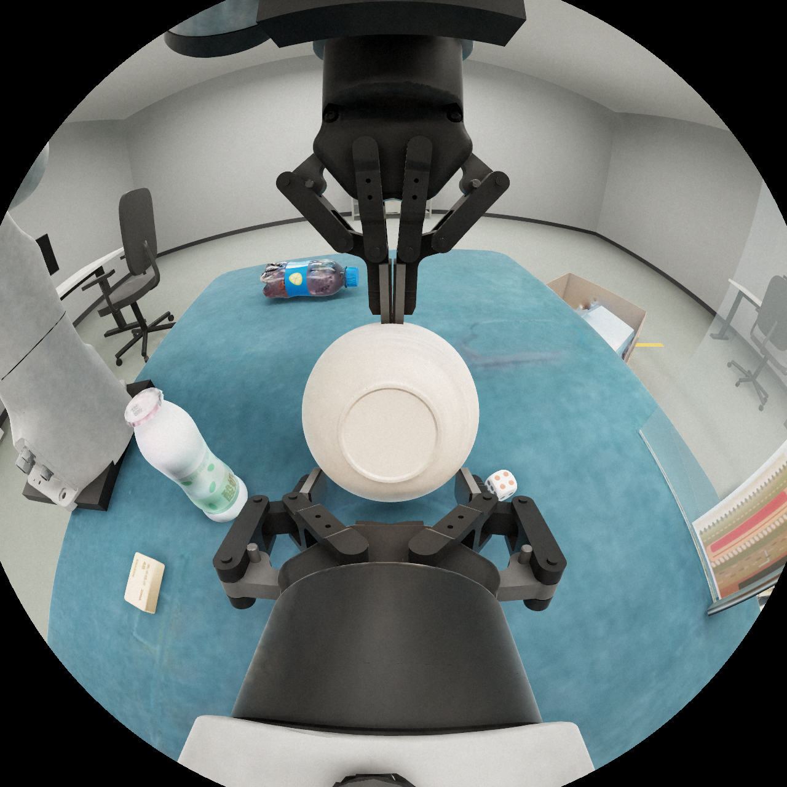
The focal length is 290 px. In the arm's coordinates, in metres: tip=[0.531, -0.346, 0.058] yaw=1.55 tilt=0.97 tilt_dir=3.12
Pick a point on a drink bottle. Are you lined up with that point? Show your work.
Drink bottle: pixel (304, 276)
Spot straight below the gripper: (391, 490)
Offset right in the picture ≈ -0.126 m
Offset up in the picture ≈ 0.296 m
Picture right, in the arm's axes = (cos(yaw), sin(yaw)) = (cos(1.55), sin(1.55)) = (0.021, 1.000)
Picture up, in the arm's axes = (-sin(yaw), cos(yaw)) = (-1.000, 0.021)
Move = offset right × picture right + offset up × picture up = -0.126 × (0.021, 1.000) + 0.296 × (-1.000, 0.021) = (-0.299, -0.120) m
Goal = tip + move = (0.531, -0.346) + (-0.299, -0.120) = (0.232, -0.466) m
Length of the move = √((-0.299)² + (-0.120)²) = 0.322 m
Lined up (within 0.02 m)? 0.322 ≥ 0.02, so no
